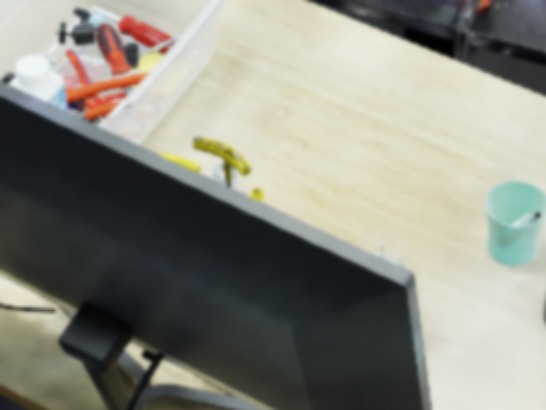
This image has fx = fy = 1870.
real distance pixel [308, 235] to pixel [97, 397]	0.58 m.
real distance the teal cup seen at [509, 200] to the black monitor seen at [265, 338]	0.59 m.
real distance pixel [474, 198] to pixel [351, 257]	0.75 m.
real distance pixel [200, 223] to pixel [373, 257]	0.18 m.
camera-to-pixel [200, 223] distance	1.68 m.
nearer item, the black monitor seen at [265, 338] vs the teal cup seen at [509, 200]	The black monitor.
